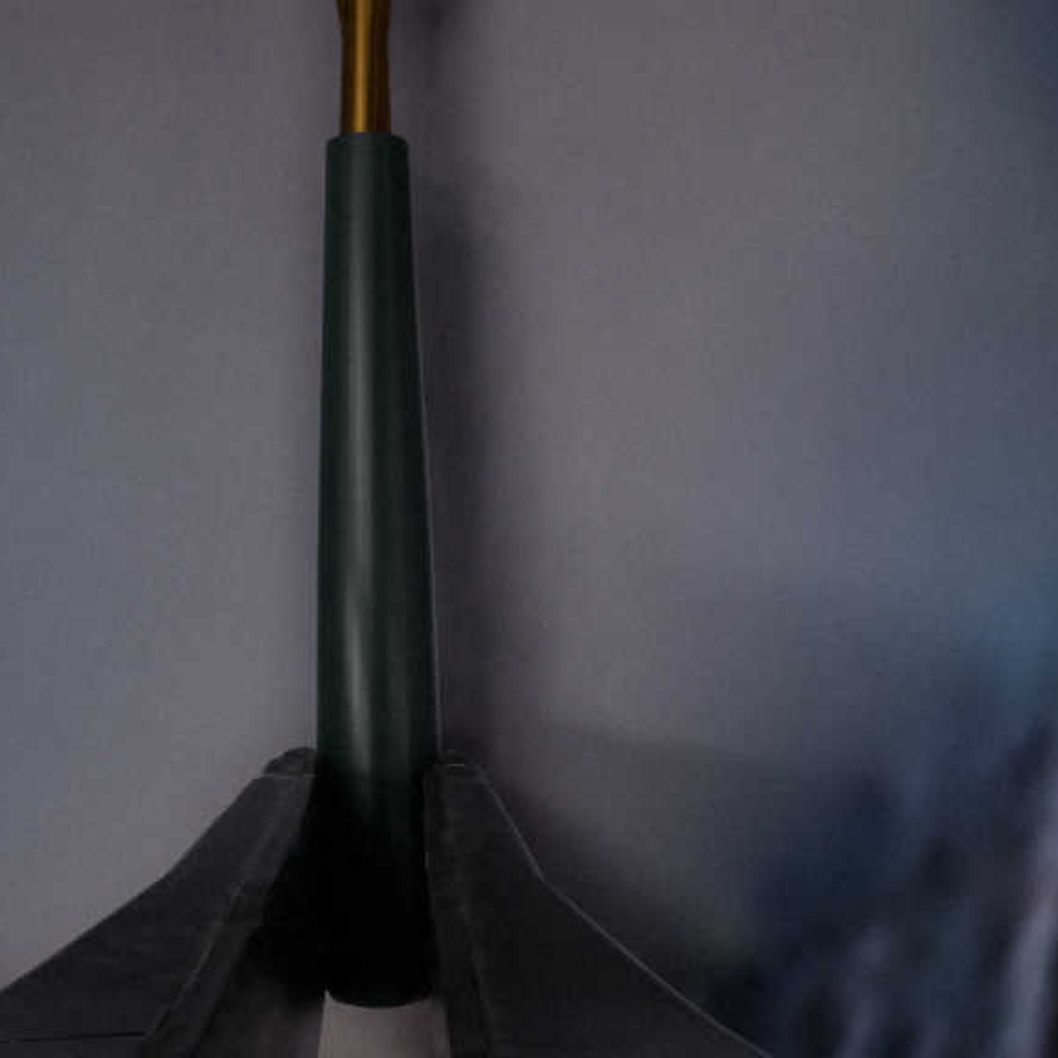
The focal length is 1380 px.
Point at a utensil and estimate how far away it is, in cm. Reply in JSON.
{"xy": [386, 763], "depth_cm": 13.6}
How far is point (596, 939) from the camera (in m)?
0.093
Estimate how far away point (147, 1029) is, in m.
0.079
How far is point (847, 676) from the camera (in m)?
0.159
